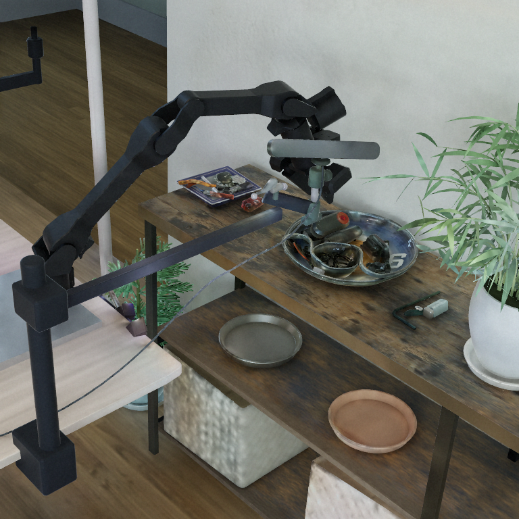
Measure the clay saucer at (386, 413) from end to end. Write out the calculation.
Physical size ≈ 19.1 cm
Edges: (328, 410), (414, 432)
Size in the image = √((414 - 328)² + (432 - 410)²) = 89 px
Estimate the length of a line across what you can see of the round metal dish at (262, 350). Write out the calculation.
Physical size ≈ 20.2 cm
Edges: (218, 340), (302, 340)
Size in the image = 302 - 218 = 84 px
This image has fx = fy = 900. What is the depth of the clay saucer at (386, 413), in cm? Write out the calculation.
Distance = focal length × physical size / size in the image = 900 × 19.1 / 89 = 193.1 cm
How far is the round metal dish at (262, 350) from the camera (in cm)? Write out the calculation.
Distance = focal length × physical size / size in the image = 900 × 20.2 / 84 = 216.4 cm
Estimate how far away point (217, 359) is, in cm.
216.1
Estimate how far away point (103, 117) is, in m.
2.501
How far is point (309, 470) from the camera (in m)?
2.302
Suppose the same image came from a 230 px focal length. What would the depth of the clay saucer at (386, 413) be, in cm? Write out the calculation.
Distance = focal length × physical size / size in the image = 230 × 19.1 / 89 = 49.4 cm
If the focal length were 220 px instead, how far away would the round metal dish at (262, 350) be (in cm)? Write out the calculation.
Distance = focal length × physical size / size in the image = 220 × 20.2 / 84 = 52.9 cm
